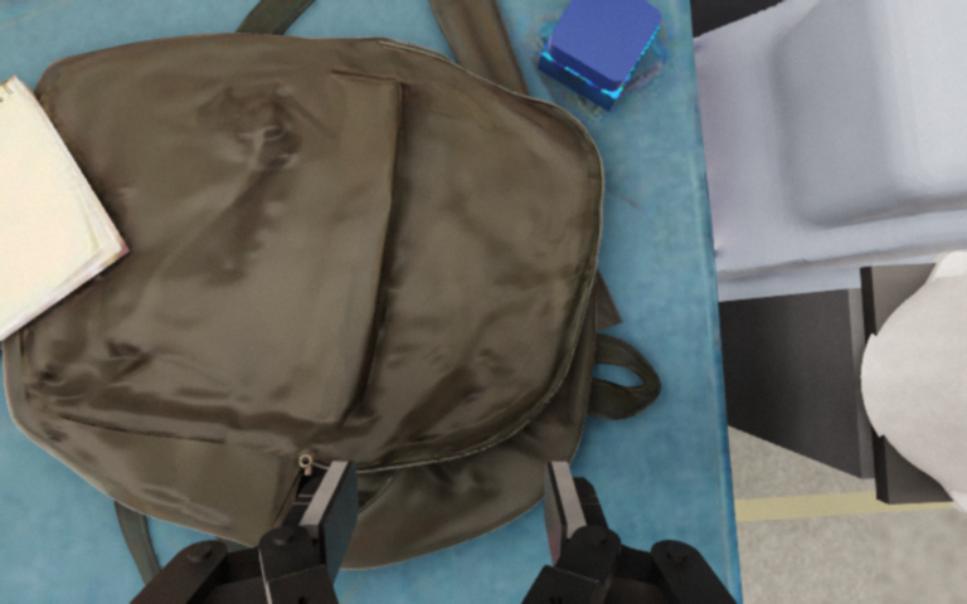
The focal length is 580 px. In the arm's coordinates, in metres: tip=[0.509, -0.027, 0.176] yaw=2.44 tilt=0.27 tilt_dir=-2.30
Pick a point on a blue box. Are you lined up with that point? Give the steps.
Blue box: pixel (599, 33)
Spot straight below the gripper: (464, 406)
Error right in the image ≈ 0.091 m
Error up in the image ≈ 0.251 m
Image right, in the arm's axes = (cos(yaw), sin(yaw)) = (cos(2.44), sin(2.44)) = (-0.764, 0.645)
Image up, in the arm's axes = (-sin(yaw), cos(yaw)) = (-0.645, -0.764)
Move = error right * image right + error up * image up = 0.091 * (-0.764, 0.645) + 0.251 * (-0.645, -0.764) = (-0.231, -0.133) m
Target = tip + move = (0.509, -0.027) + (-0.231, -0.133) = (0.278, -0.160) m
Distance to move = sqrt((-0.231)^2 + (-0.133)^2) = 0.267 m
Lined up (within 0.02 m)? 0.267 >= 0.02, so no
